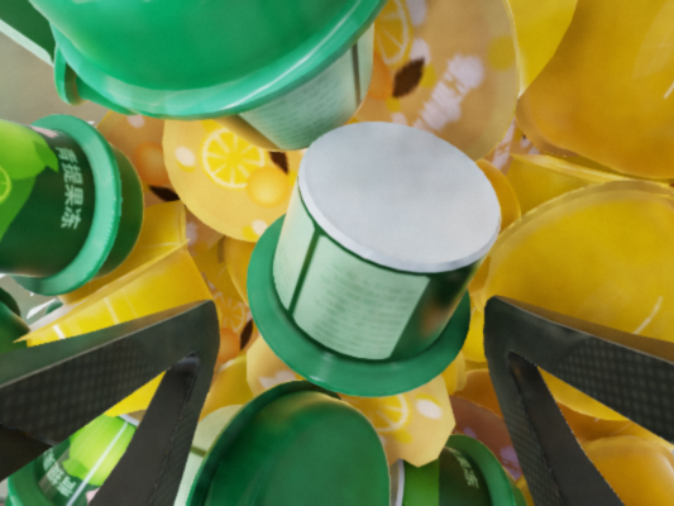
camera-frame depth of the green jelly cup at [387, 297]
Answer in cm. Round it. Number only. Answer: 6
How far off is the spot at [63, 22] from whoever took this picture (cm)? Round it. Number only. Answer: 4
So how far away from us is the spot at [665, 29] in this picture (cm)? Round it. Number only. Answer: 7
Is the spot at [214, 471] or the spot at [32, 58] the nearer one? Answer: spot at [214, 471]
